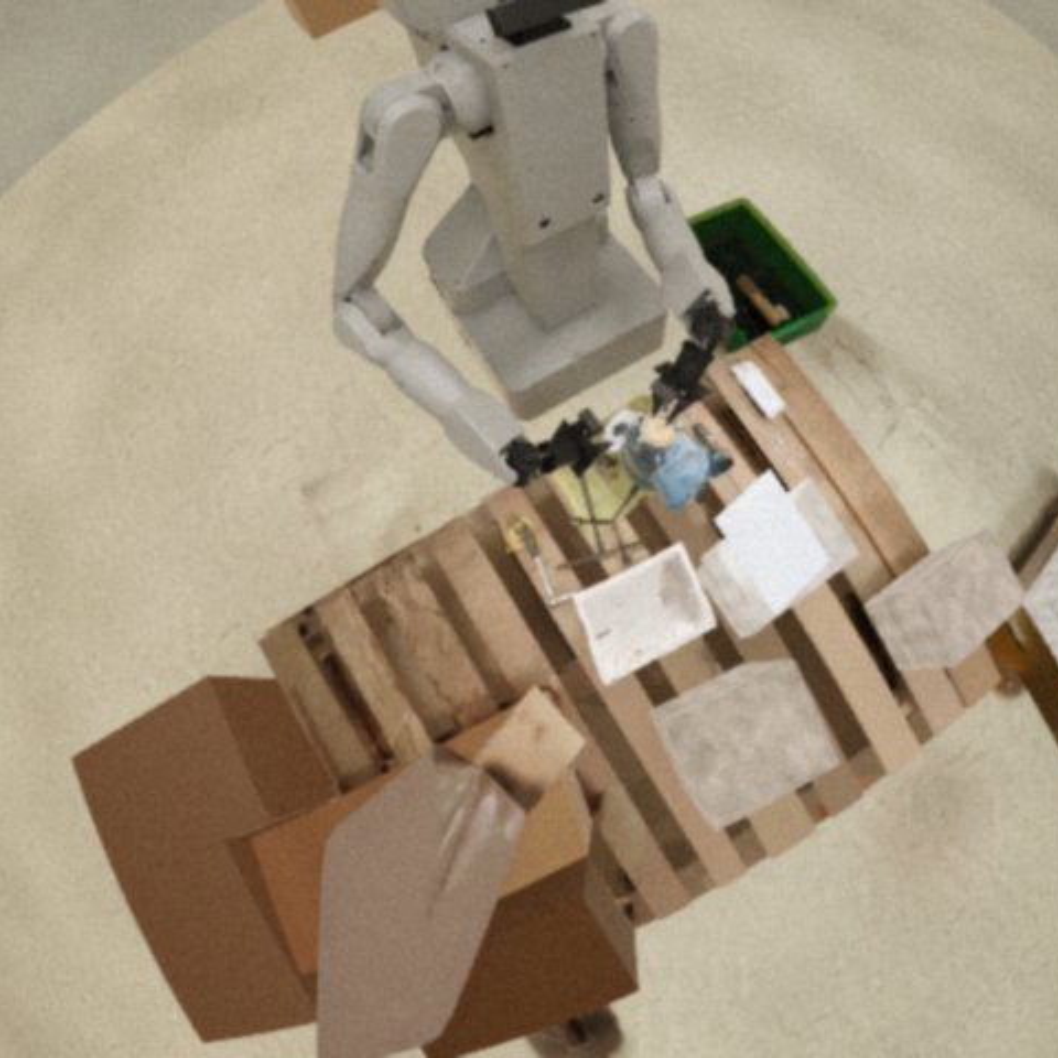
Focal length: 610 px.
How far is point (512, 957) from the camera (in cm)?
87.3
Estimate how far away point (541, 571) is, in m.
1.282
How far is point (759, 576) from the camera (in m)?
0.974
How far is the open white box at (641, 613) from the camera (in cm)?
116.2
